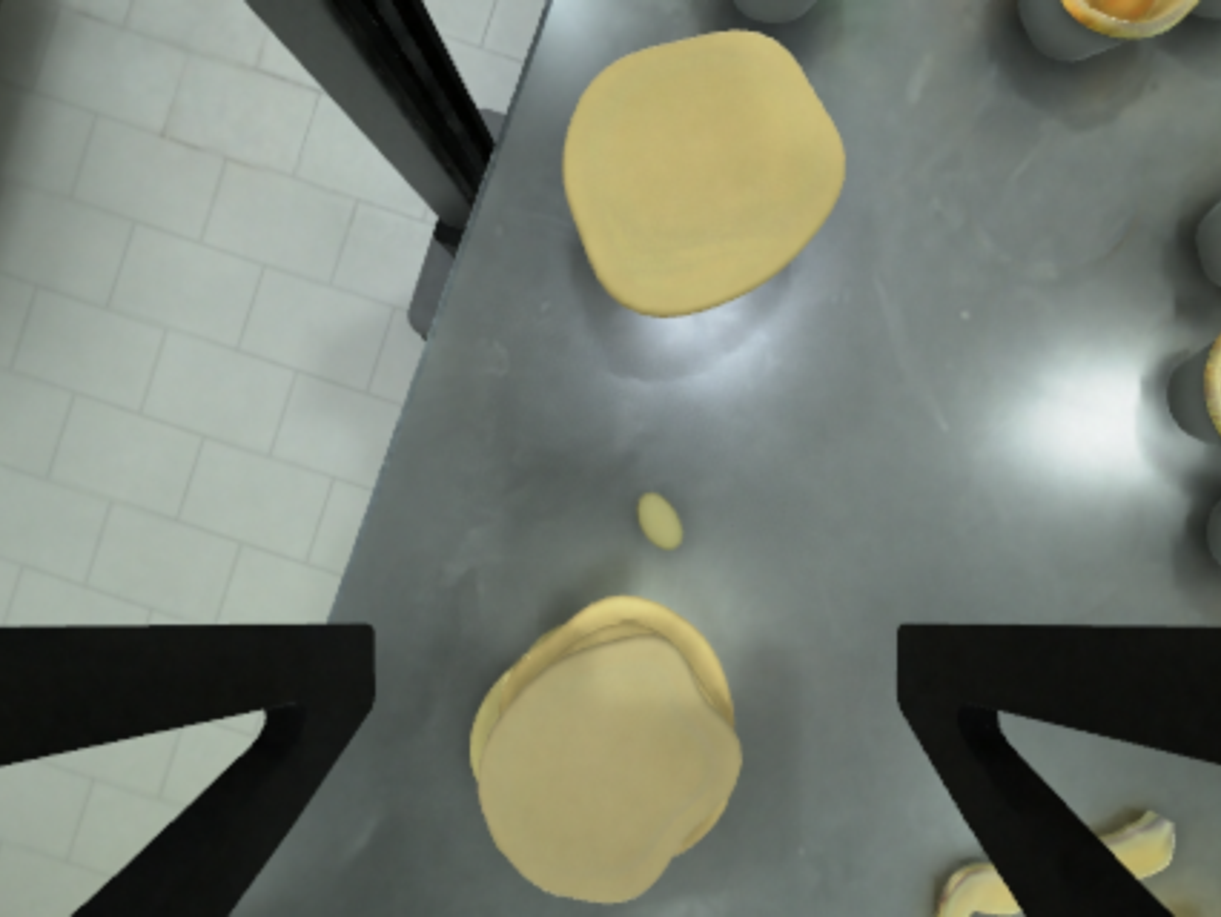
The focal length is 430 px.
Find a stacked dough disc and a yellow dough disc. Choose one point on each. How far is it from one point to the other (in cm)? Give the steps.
Stacked dough disc: at (560, 640), depth ≈ 12.6 cm
Yellow dough disc: at (560, 775), depth ≈ 11.8 cm
Offset in the image plane ≈ 3.4 cm
Depth offset = 12.6 − 11.8 = 0.8 cm
Distance = √(offset in the image plane² + depth offset²) = √(3.4² + 0.8²) = 3.5 cm
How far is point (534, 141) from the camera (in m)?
0.147
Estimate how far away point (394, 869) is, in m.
0.149
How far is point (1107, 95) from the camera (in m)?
0.147
